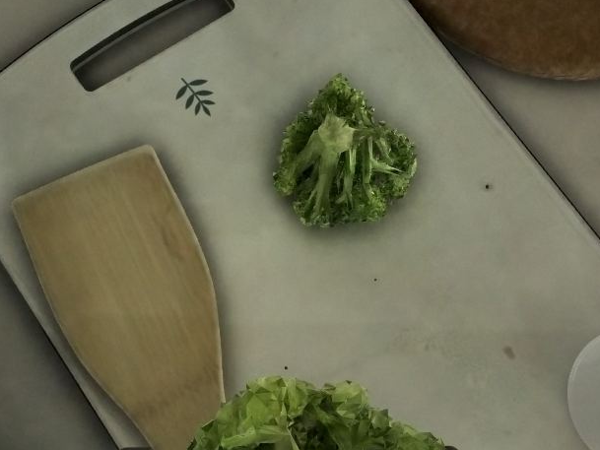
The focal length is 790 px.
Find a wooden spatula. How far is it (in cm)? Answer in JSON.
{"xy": [126, 321], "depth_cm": 30.9}
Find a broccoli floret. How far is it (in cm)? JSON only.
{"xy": [320, 150], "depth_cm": 30.9}
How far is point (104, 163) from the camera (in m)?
0.321
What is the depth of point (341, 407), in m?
0.149
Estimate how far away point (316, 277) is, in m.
0.324
